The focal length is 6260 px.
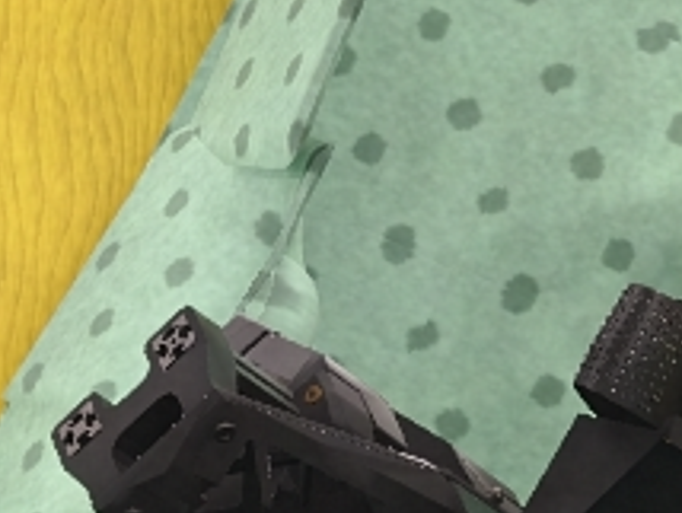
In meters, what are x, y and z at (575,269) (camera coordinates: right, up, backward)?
(0.058, -0.003, -1.556)

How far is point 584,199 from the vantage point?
1561 millimetres

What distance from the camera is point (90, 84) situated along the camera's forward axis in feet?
5.26

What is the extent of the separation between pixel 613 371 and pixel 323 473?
0.263ft

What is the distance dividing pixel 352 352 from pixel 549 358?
0.165ft

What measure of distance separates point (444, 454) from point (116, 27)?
0.20 meters

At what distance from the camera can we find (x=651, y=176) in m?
1.56

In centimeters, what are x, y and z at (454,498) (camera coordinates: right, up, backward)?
(2.5, -5.4, -140.7)

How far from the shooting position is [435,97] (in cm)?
157.7

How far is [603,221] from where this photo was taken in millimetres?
1558

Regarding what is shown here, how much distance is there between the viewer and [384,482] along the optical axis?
1.40 metres

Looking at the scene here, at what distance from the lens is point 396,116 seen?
157.8 centimetres

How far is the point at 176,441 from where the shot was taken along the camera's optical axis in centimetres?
138.4

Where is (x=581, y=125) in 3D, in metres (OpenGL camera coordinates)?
(0.060, 0.033, -1.567)

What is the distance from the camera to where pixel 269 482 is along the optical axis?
138.9 centimetres
